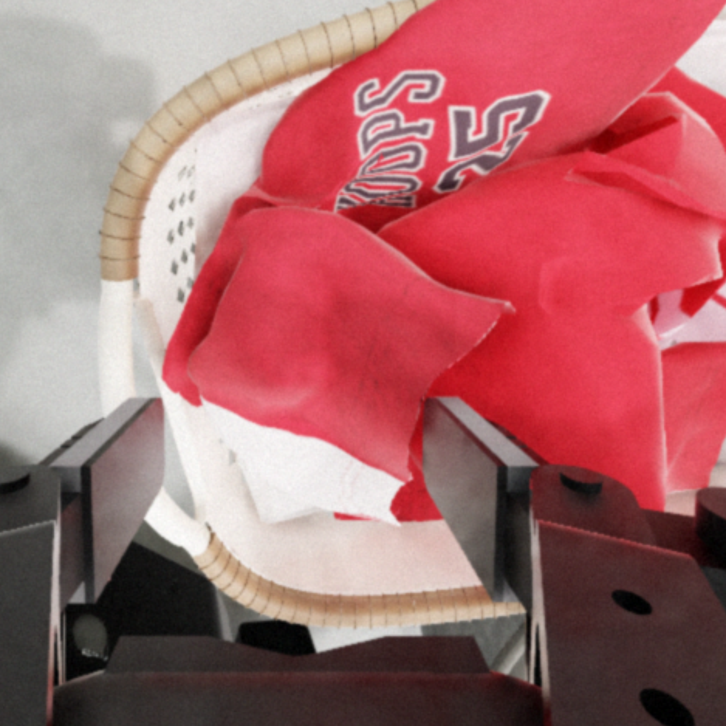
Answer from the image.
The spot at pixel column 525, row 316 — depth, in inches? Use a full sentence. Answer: The camera's distance to the spot at pixel column 525, row 316 comes out to 4.6 inches.
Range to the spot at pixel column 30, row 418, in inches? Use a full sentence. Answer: The camera's distance to the spot at pixel column 30, row 418 comes out to 10.1 inches.
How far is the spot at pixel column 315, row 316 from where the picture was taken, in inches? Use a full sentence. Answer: From where the picture was taken, the spot at pixel column 315, row 316 is about 4.6 inches away.
